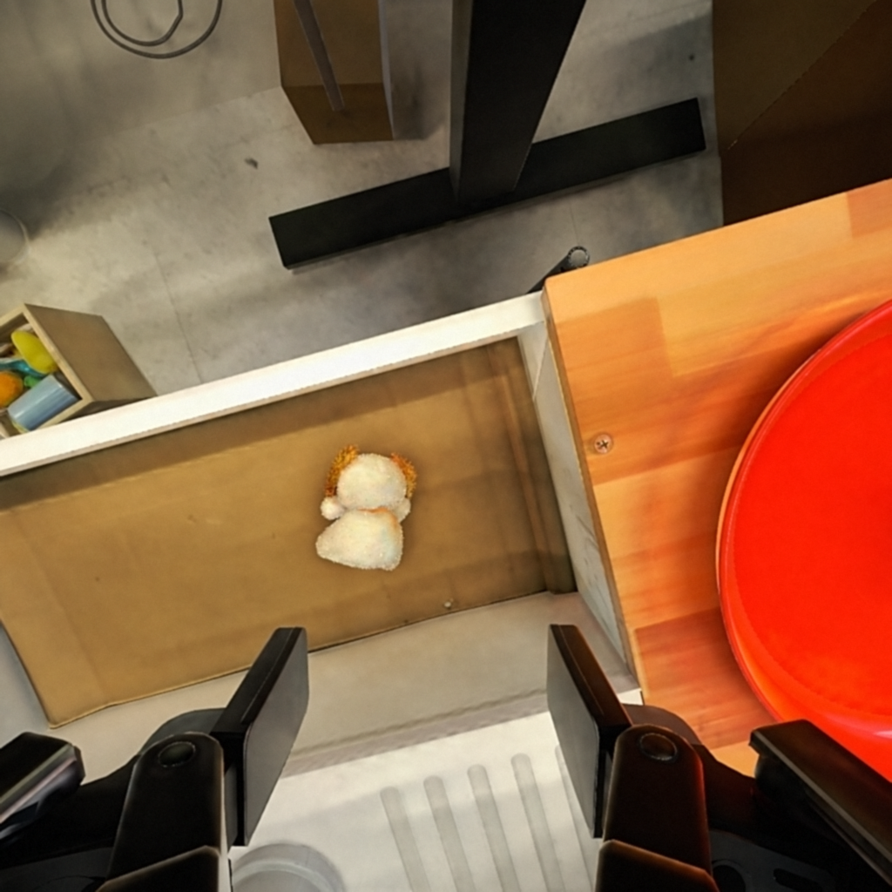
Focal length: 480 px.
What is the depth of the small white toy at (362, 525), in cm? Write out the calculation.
Actual size ≈ 5.7 cm
Edges: (356, 566), (375, 453)
Apparent size = √((375 − 356)² + (566 − 453)²) = 115 px
Depth = focal length × actual size ÷ apparent size = 480 × 5.7 ÷ 115 = 23.8 cm
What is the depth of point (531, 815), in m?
0.197
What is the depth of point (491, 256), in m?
0.706
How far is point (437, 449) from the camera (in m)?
0.264
